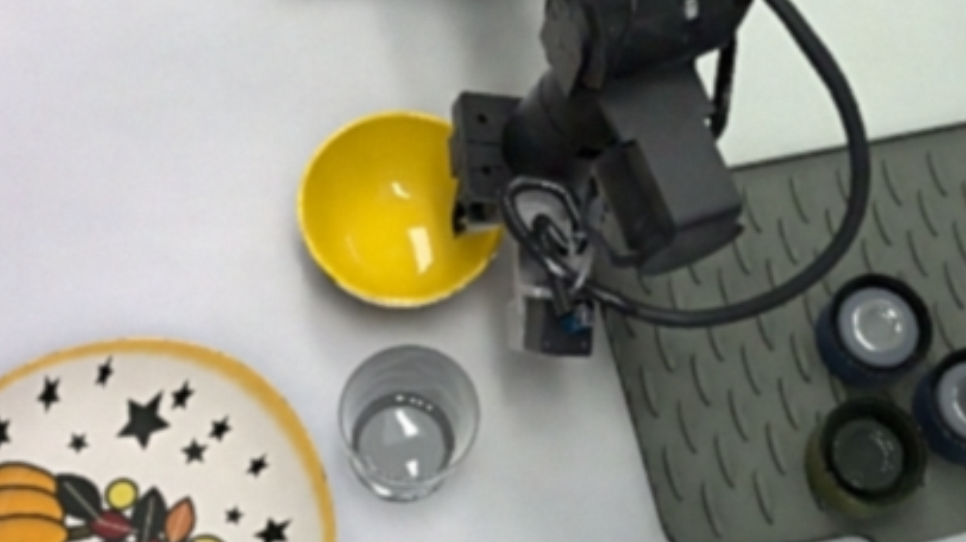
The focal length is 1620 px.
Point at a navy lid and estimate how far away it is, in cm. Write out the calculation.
Position in the image: (881, 310)
Edge pixels: (832, 373), (915, 290)
Apparent span = √((915 − 832)² + (373 − 290)²) = 117 px
Actual span ≈ 7.1 cm
Depth = focal length × actual span / apparent span = 1620 × 7.1 / 117 = 98.3 cm
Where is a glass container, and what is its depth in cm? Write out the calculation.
Position in the image: (403, 450)
Edge pixels: (346, 383), (461, 459)
Apparent span = √((461 − 346)² + (459 − 383)²) = 138 px
Actual span ≈ 7.3 cm
Depth = focal length × actual span / apparent span = 1620 × 7.3 / 138 = 85.7 cm
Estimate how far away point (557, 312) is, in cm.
81.7
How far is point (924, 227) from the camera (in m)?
1.033
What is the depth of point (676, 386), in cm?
95.8
